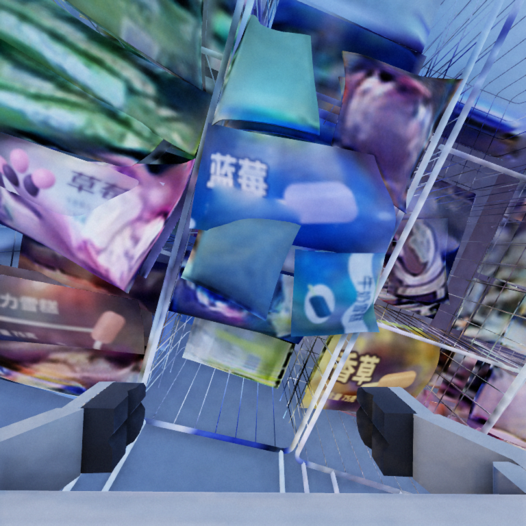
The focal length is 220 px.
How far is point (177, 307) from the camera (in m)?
0.211
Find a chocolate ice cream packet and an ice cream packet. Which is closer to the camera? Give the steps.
Chocolate ice cream packet: at (118, 316), depth: about 22.2 cm
Ice cream packet: at (345, 281), depth: about 17.2 cm
Depths: 17.2 < 22.2
Closer: ice cream packet
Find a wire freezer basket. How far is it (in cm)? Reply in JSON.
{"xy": [486, 68], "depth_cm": 17.0}
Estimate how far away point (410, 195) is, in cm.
19.0
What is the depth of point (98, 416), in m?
0.061
